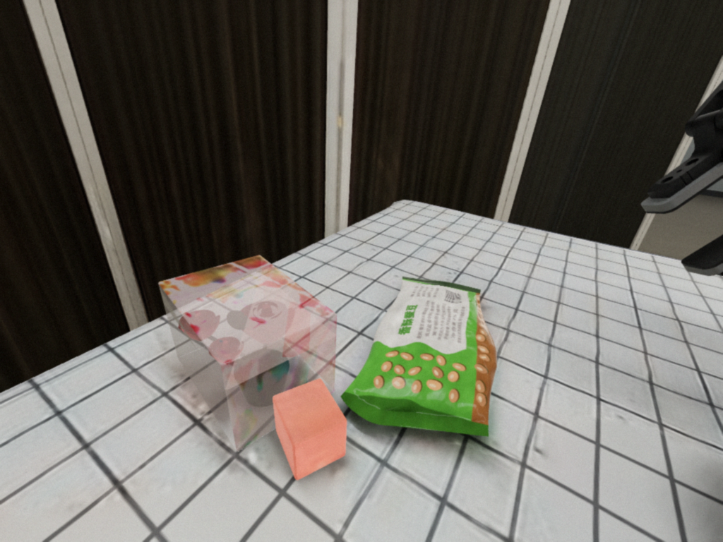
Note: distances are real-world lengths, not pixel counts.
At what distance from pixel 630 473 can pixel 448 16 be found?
0.816 metres

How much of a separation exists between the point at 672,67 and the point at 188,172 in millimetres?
1219

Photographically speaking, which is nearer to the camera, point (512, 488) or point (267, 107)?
point (512, 488)

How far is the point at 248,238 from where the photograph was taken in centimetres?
78.7

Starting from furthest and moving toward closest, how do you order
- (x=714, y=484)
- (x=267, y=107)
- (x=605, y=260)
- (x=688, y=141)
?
(x=688, y=141)
(x=267, y=107)
(x=605, y=260)
(x=714, y=484)

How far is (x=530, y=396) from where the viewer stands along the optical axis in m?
0.253

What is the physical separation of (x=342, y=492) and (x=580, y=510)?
13.3 centimetres

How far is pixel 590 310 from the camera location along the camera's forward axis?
369mm

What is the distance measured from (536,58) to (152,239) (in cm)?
99.7

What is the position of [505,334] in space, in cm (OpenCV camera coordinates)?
(14.1, 6.2, 32.1)

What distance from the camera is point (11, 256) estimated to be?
0.540 meters

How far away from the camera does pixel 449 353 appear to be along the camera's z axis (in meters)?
0.253

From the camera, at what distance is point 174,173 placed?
69.0 cm

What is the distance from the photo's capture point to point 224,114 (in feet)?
2.164

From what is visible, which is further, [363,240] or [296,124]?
[296,124]

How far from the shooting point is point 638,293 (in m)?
0.411

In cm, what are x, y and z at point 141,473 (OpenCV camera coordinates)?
(-12.4, 11.5, 18.5)
